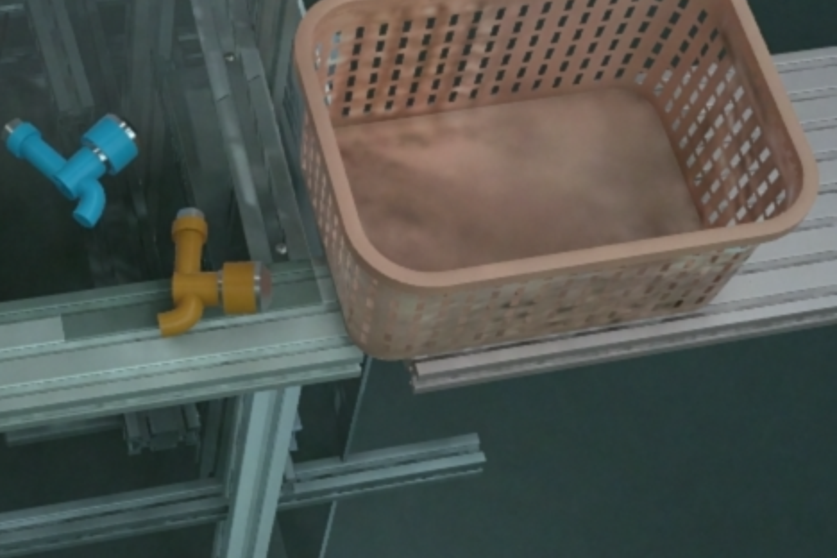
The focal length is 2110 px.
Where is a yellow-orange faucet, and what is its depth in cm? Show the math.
Pixel: (217, 288)
Edges: (173, 271), (271, 287)
Size in the image = √((271 − 173)² + (287 − 271)²) = 99 px
True size ≈ 7.4 cm
Depth = focal length × true size / size in the image = 2110 × 7.4 / 99 = 157.7 cm
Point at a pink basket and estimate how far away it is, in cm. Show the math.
Pixel: (541, 194)
Edges: (305, 185), (792, 104)
Size in the image = √((792 − 305)² + (185 − 104)²) = 494 px
True size ≈ 35.3 cm
Depth = focal length × true size / size in the image = 2110 × 35.3 / 494 = 150.8 cm
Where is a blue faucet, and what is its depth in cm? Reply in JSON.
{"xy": [118, 133], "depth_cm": 157.8}
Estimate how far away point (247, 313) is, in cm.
153.0
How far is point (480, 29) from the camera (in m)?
1.588
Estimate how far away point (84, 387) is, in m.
1.512
